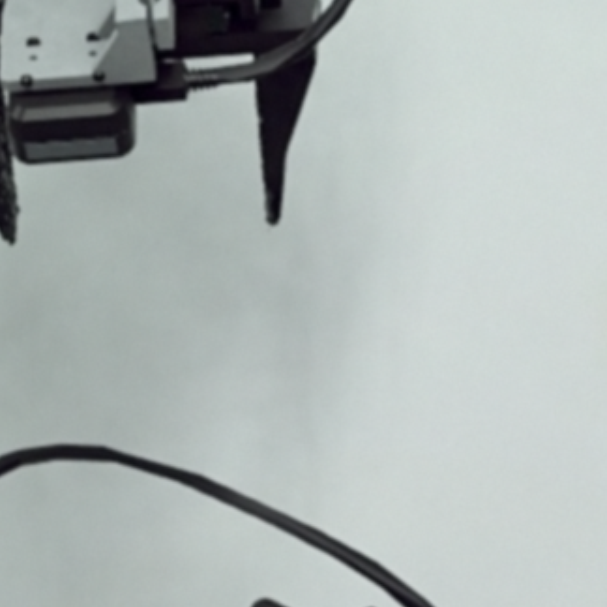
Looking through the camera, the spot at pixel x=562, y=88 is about 1.55 m away.
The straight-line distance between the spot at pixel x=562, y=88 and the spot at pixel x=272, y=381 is 0.18 m.
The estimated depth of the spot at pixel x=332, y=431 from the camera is 1.54 m.
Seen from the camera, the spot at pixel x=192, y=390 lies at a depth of 1.55 m.
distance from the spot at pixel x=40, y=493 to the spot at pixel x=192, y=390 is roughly 0.08 m
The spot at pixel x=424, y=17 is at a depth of 1.56 m.
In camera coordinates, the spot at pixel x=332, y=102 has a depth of 1.56 m.
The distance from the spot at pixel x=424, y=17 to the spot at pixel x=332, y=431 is 0.18 m.
